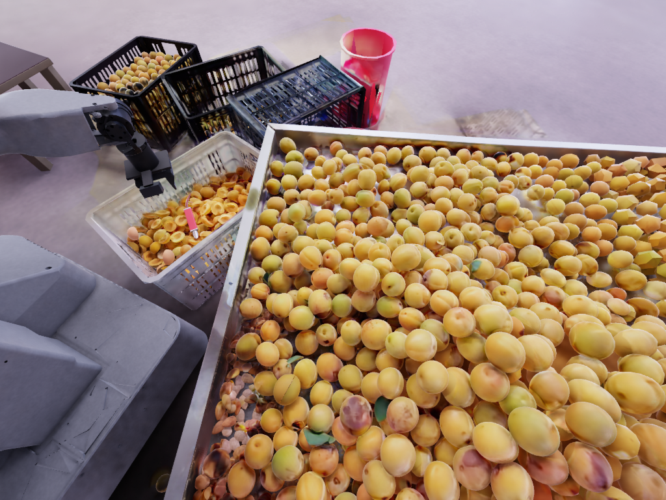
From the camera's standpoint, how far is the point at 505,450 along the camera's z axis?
11.94 inches

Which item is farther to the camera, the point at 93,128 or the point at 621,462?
the point at 93,128

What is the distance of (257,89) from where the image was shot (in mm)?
1060

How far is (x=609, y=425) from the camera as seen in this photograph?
0.950ft

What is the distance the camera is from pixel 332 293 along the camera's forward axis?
1.706ft

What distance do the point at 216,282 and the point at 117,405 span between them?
0.42 meters

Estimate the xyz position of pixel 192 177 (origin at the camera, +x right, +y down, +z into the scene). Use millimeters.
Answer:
(-518, -267, 1015)

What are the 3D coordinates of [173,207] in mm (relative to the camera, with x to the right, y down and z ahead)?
(-577, -155, 1002)

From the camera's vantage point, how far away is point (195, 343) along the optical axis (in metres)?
0.77

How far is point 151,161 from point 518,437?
2.778 ft

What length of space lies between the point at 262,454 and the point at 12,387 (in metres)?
0.46

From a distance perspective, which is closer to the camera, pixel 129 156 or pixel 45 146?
pixel 45 146

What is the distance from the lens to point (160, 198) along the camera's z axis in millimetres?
962

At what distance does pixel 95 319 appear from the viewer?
69.0 centimetres

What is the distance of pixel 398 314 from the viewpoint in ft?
1.47

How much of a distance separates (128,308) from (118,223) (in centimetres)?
35.2

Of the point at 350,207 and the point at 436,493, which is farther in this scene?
the point at 350,207
